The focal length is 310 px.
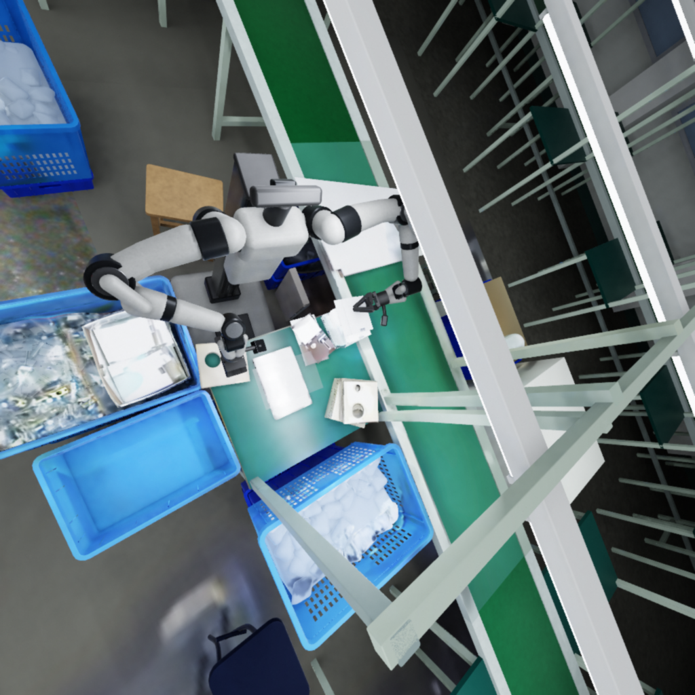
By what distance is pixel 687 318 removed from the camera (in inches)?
39.68

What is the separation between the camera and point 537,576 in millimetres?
1708

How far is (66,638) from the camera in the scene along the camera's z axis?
1400 millimetres

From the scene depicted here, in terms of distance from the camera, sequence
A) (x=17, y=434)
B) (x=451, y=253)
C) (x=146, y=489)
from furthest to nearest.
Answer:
(x=146, y=489)
(x=17, y=434)
(x=451, y=253)

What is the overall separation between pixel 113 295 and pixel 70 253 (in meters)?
1.436

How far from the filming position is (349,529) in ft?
4.334

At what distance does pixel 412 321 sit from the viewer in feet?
5.303

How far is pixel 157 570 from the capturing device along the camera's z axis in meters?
1.586

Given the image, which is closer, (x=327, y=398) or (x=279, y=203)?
(x=279, y=203)

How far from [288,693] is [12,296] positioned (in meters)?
2.201

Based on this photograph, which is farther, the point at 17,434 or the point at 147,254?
the point at 17,434

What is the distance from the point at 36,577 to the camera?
1.390 meters

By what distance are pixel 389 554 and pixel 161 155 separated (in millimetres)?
2530

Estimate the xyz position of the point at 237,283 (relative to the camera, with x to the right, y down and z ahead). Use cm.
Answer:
(-41.2, -24.0, 116.7)

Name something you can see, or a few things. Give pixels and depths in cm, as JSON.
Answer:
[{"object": "blue slotted basket", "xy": [416, 512], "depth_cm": 140.2}, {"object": "white rectangular sheet", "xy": [357, 319], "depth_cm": 132.4}, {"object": "blue crate", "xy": [74, 146], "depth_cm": 141.6}, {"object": "empty blue bin", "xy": [163, 440], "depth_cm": 116.5}]

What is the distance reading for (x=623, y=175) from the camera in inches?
41.85

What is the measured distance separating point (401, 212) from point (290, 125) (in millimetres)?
916

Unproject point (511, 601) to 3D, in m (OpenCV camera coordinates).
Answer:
(0.842, 1.306, 1.604)
